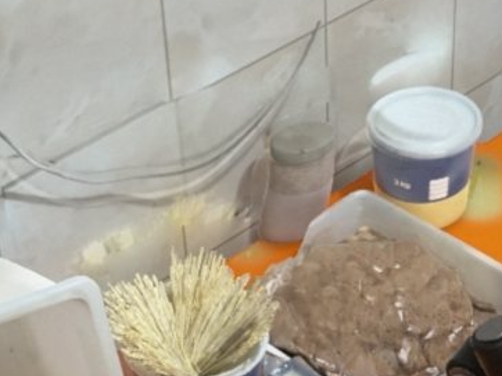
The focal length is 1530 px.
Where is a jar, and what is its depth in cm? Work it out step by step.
Pixel: (294, 156)
Edges: (289, 242), (307, 120)
Size in the image = √((307 − 289)² + (242 − 120)²) = 123 px
Actual size ≈ 19.9 cm
Depth = focal length × actual size / size in the image = 1530 × 19.9 / 123 = 247.5 cm
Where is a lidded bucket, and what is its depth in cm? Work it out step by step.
Pixel: (433, 165)
Edges: (371, 143), (472, 165)
Size in the image = √((472 − 371)² + (165 − 143)²) = 103 px
Actual size ≈ 17.0 cm
Depth = focal length × actual size / size in the image = 1530 × 17.0 / 103 = 252.5 cm
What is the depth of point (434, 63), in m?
2.655
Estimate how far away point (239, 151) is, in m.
2.352
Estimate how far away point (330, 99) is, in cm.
247.2
